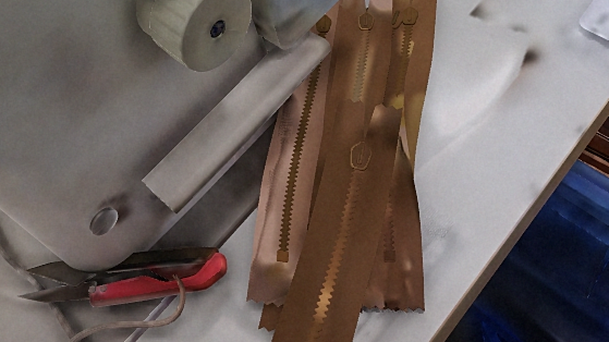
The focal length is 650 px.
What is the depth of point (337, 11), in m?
0.414
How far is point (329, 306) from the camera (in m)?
0.266
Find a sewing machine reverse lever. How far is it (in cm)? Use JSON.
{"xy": [202, 150], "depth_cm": 29.6}
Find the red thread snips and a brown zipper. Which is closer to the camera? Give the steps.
Red thread snips: at (192, 272), depth: about 33.4 cm
Brown zipper: at (337, 269), depth: about 27.4 cm
Comparison: 27.4 < 33.4
Answer: brown zipper
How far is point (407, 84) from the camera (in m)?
0.373
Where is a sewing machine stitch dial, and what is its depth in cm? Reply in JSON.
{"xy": [168, 12], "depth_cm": 24.4}
